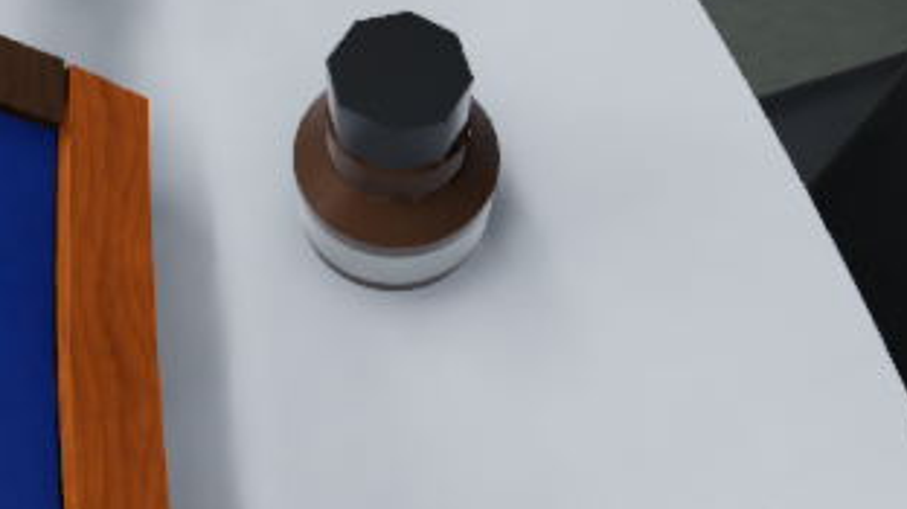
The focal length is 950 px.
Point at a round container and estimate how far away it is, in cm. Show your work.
Location: (361, 225)
Opposite edges: (296, 185), (493, 197)
Size in pixels = sqrt((493 - 296)**2 + (197 - 185)**2) = 197 px
Real size ~ 4.8 cm
Distance = focal length * real size / size in pixels = 950 * 4.8 / 197 = 23.1 cm
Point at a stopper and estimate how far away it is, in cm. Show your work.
Location: (385, 71)
Opposite edges: (385, 14), (415, 165)
Size in pixels = sqrt((415 - 385)**2 + (165 - 14)**2) = 154 px
Real size ~ 3.4 cm
Distance = focal length * real size / size in pixels = 950 * 3.4 / 154 = 21.0 cm
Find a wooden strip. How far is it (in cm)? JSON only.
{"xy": [109, 365], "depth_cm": 18.9}
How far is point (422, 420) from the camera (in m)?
0.235
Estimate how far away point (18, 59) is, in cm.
20.3
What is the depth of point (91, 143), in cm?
21.1
